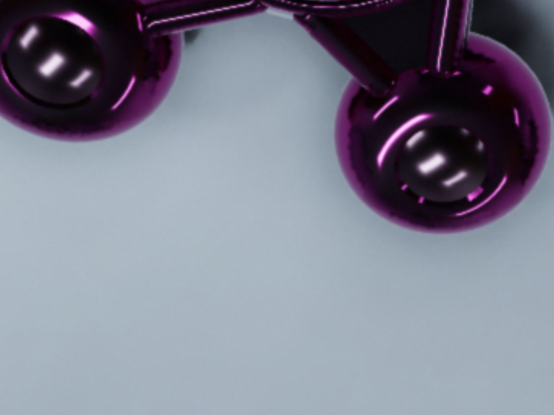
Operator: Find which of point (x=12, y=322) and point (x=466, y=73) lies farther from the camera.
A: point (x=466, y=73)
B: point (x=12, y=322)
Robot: B
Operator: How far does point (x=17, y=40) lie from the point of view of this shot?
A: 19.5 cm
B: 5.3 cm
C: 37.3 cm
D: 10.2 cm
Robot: D
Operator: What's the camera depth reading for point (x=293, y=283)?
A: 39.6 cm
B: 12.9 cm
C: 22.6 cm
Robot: B
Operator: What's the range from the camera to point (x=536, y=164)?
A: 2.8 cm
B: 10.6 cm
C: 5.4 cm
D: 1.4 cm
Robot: B
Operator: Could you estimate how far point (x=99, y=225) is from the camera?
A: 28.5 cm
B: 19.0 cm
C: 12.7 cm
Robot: C
